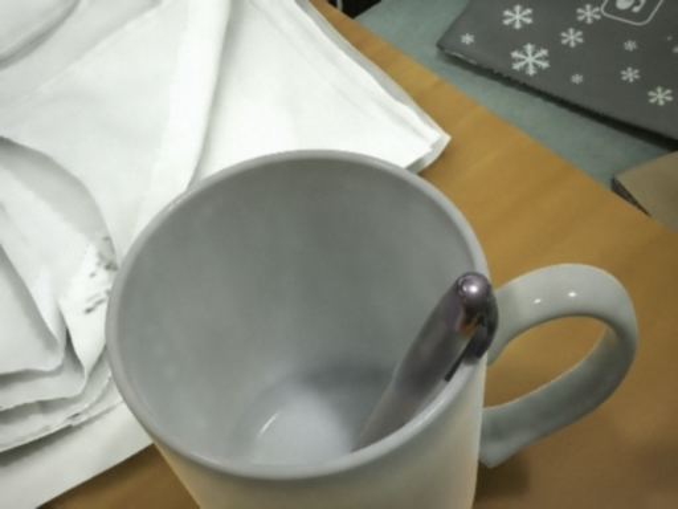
Q1. In terms of depth, which comes first from the camera: point <413, 439> or point <616, 443>?
a) point <413, 439>
b) point <616, 443>
A1. a

Q2. Could you check which is nearer to the camera, point <627, 4> or point <670, 345>?
a) point <627, 4>
b) point <670, 345>
A2. b

Q3. Judging by depth only, is point <478, 74> nearer to the viewer than point <364, 29>?
a) Yes
b) No
A3. b

Q4. What's the depth to point <82, 92>?
a) 21.1 cm
b) 40.3 cm
c) 11.0 cm
A4. b

Q5. How far is point <478, 74> from point <413, 439>?
a) 99.8 cm
b) 67.2 cm
A5. b

